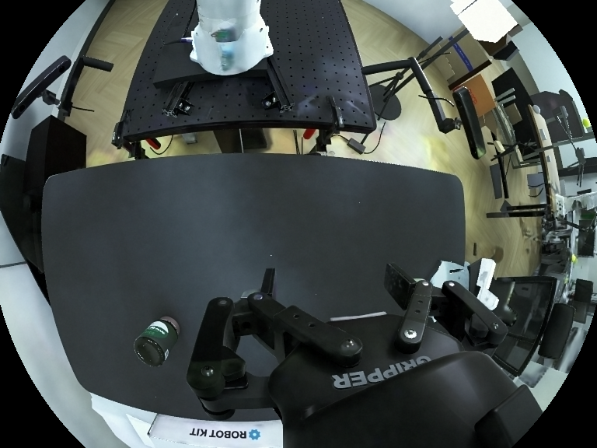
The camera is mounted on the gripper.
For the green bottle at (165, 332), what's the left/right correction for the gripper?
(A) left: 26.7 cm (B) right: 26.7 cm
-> (A) left: 26.7 cm
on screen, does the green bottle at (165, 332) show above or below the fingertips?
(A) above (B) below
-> (B) below
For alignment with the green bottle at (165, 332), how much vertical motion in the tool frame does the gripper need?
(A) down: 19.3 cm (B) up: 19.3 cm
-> (A) down: 19.3 cm
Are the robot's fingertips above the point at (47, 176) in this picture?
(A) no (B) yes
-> (A) no
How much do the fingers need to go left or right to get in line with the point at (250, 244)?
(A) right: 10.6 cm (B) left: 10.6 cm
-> (B) left: 10.6 cm
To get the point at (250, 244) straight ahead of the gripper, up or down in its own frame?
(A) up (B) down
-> (B) down
